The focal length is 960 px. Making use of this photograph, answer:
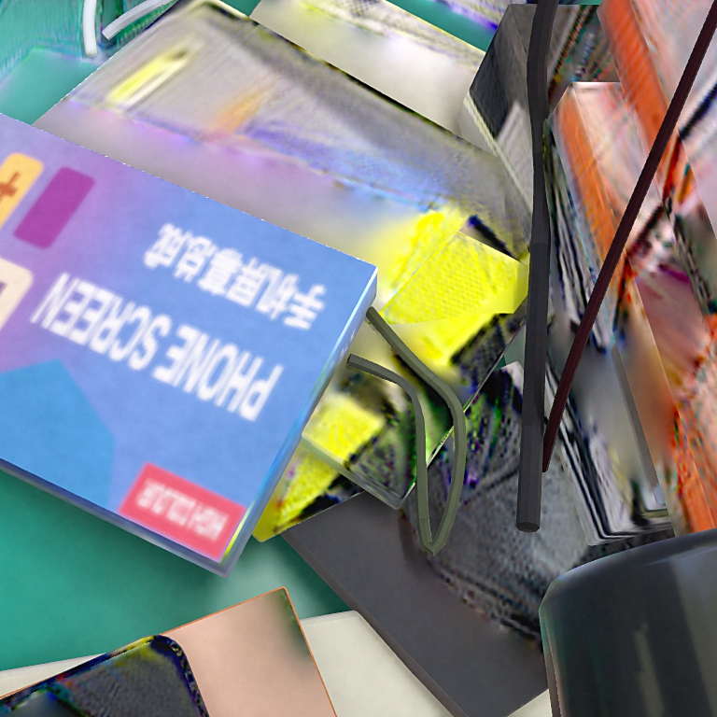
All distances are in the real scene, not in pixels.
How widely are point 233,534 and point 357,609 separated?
54mm

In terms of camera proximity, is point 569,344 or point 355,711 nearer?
point 355,711

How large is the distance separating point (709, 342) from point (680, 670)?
0.19 m

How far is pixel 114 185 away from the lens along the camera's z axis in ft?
1.14

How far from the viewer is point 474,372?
34.1 centimetres

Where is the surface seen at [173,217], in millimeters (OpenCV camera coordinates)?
(-66, -50, 341)

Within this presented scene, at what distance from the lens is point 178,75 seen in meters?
0.39

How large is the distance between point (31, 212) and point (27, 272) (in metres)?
0.03

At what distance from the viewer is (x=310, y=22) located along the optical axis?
43.8 cm

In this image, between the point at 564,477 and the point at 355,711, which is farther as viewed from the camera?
the point at 564,477

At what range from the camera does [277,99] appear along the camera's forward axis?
39.4cm

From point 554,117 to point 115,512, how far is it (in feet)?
0.67

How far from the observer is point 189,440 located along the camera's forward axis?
305 mm

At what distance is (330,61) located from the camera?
0.43m

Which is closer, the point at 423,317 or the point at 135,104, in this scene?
the point at 423,317

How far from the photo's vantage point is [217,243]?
1.104 ft

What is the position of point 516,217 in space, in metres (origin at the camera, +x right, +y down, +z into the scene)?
(0.062, -0.056, 0.377)
